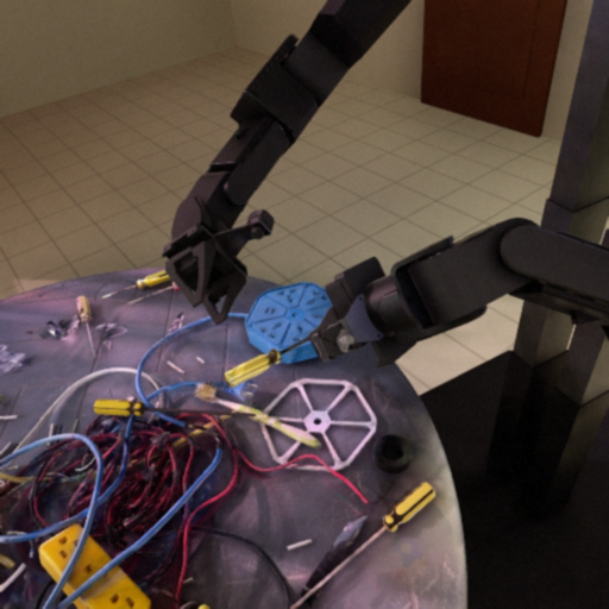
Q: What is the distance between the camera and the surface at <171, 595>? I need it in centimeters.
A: 52.4cm
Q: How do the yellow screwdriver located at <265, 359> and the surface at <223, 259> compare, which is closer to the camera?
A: The yellow screwdriver located at <265, 359>
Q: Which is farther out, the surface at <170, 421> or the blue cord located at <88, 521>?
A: The surface at <170, 421>
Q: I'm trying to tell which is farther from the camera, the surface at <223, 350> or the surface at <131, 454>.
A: The surface at <223, 350>
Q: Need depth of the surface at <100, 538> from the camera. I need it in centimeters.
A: 54.9cm
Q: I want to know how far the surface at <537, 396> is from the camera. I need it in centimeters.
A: 93.7cm
